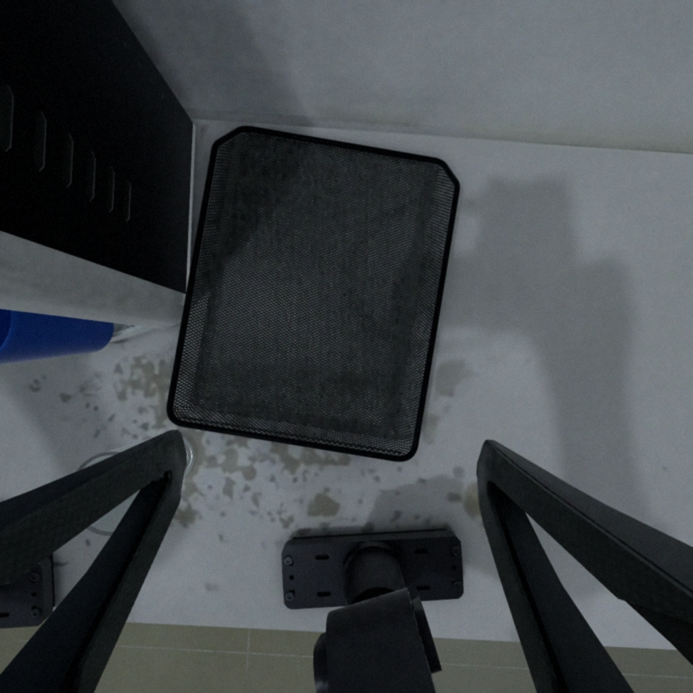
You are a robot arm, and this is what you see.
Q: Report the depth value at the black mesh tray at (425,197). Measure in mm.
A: 340 mm.
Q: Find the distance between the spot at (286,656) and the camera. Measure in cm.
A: 104.7 cm.
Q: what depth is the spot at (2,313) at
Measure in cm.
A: 26.0 cm.
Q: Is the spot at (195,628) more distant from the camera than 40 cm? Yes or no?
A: Yes.
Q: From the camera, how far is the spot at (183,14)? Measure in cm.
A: 24.6 cm.
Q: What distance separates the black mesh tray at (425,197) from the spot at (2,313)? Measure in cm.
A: 43.6 cm.
